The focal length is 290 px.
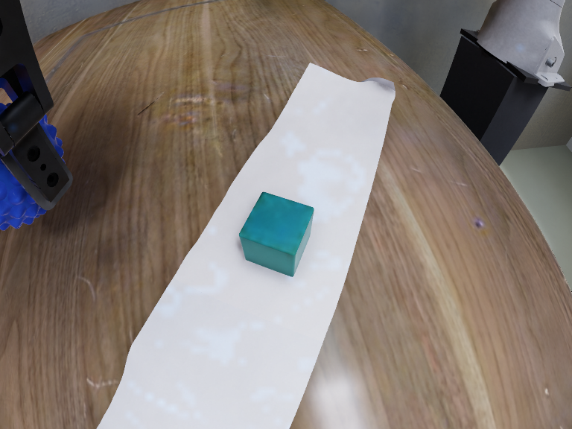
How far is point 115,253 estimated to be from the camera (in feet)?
0.48

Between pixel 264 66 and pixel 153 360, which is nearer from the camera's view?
pixel 153 360

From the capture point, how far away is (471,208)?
0.17 meters

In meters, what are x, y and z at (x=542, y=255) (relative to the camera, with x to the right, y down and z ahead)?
(0.180, 0.028, 0.143)

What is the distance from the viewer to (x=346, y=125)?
19.9 centimetres

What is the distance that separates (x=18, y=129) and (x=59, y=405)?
0.445 ft

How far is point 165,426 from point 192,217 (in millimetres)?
113

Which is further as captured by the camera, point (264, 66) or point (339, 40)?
point (339, 40)

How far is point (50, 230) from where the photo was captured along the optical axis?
0.15 meters

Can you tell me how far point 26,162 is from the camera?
7.7cm

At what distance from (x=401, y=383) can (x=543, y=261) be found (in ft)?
0.45

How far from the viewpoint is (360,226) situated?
0.511ft

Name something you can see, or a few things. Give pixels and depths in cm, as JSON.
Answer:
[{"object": "small green cube", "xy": [279, 240], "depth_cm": 12.0}]

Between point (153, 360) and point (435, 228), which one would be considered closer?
point (153, 360)

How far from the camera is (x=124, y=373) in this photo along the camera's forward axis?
0.348 ft

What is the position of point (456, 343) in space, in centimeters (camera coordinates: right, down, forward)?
(8.7, 6.5, 11.7)

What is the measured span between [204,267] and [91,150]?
0.15 metres

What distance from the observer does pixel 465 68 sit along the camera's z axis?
411mm
